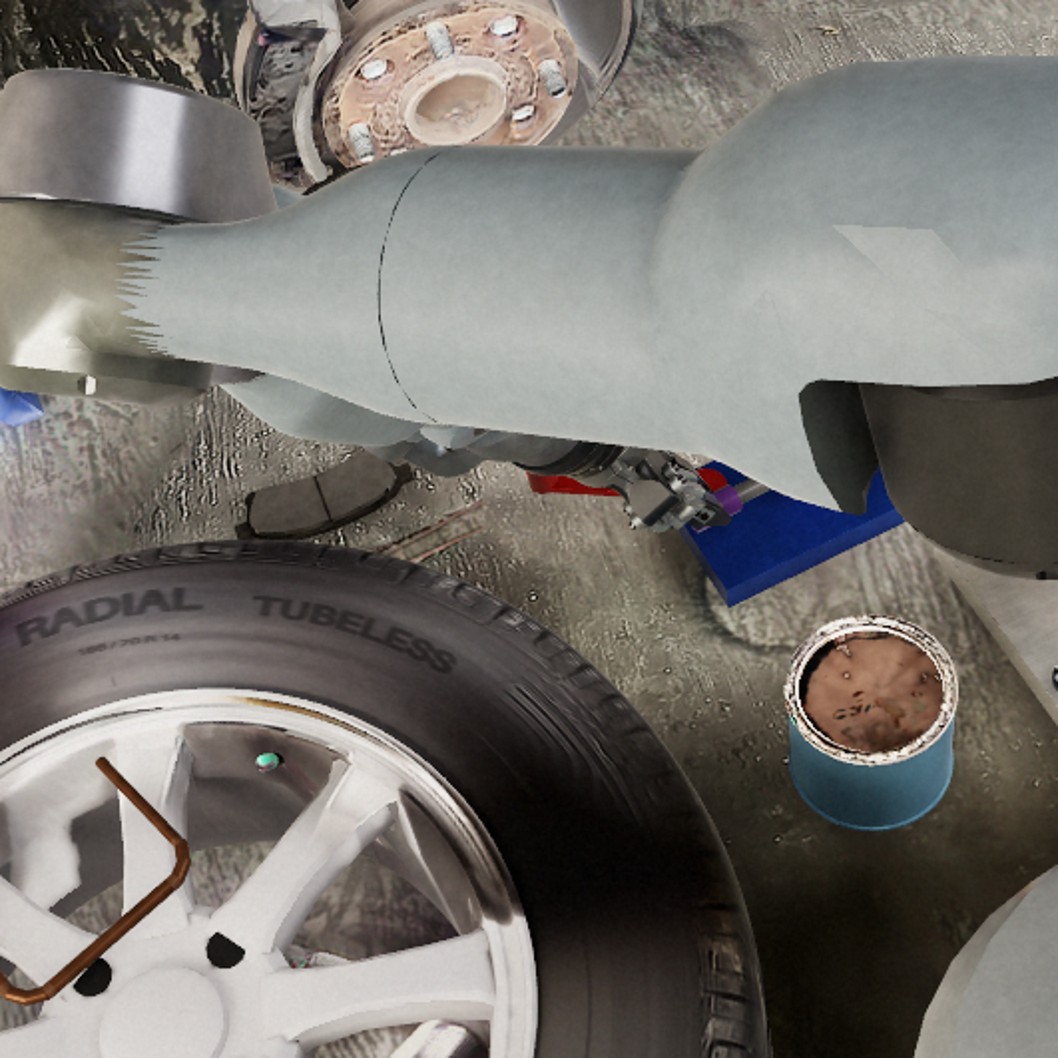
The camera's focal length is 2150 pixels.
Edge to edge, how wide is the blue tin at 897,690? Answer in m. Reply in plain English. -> Approximately 0.093 m.
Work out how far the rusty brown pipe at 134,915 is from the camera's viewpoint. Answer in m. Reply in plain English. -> It's 1.139 m away.
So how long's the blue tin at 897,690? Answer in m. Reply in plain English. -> I'd guess 0.131 m.
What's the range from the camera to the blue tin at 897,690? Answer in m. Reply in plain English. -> Close to 1.257 m.
